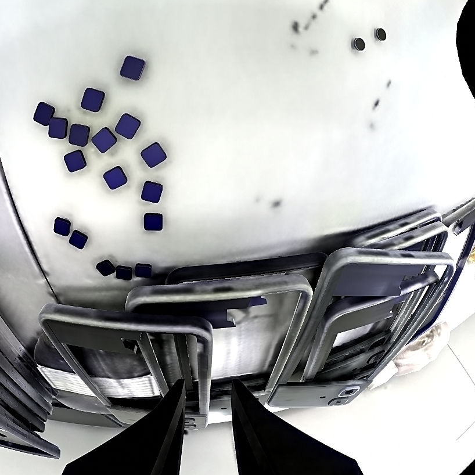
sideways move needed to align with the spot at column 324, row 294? 5.4 centimeters to the right.
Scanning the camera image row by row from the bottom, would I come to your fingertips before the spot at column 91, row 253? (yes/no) Yes.
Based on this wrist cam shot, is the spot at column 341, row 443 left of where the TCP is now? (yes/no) No.
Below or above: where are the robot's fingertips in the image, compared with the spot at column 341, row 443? Above.
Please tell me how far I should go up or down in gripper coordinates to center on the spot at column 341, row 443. 21.9 centimeters down.
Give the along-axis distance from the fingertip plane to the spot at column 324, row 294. 0.9 centimeters.
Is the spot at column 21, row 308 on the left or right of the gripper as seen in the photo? Left.
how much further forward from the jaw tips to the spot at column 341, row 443 7.0 centimeters.
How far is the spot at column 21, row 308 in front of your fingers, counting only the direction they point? 1.8 centimeters.
